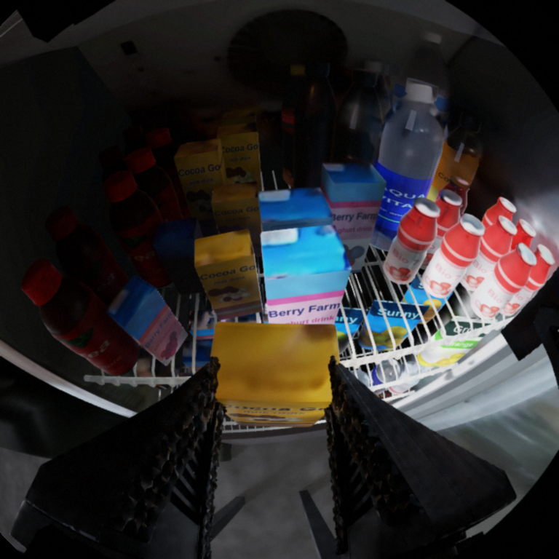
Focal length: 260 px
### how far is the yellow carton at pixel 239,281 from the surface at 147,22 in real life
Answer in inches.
12.0

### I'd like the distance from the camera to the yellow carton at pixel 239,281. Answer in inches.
8.3

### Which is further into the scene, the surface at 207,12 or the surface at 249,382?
surface at 207,12

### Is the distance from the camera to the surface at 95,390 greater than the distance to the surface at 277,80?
No

